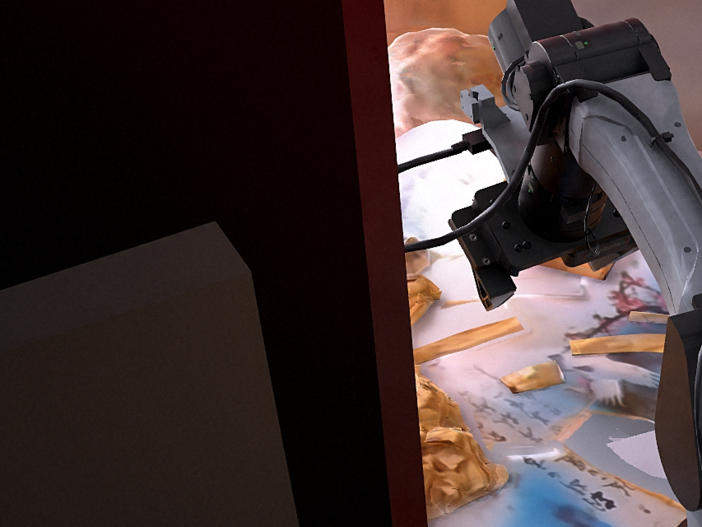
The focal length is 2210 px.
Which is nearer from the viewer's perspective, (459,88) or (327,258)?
(327,258)

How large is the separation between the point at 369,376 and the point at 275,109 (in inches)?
7.22

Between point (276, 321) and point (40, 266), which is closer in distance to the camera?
point (276, 321)

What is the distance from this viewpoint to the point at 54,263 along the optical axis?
1.430 m

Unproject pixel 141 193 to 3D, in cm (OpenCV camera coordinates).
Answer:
(-12.6, -4.2, 133.6)

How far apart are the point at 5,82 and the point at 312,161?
230 millimetres

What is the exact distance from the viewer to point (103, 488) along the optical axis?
92.4cm

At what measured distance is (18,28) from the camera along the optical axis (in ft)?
4.306

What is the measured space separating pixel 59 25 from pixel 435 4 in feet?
4.906

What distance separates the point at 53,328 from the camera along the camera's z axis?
0.878m

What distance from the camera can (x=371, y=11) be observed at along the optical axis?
1175 mm

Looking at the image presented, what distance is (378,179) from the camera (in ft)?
4.056

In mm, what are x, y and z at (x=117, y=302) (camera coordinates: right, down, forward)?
(-94, 16, 887)

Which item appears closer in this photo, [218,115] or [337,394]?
[218,115]

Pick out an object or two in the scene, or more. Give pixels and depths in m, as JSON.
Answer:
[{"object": "tan strip", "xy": [502, 330], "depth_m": 1.955}]

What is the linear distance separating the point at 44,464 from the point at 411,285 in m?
1.106

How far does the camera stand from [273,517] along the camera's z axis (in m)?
0.968

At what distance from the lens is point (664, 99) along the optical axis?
1.307m
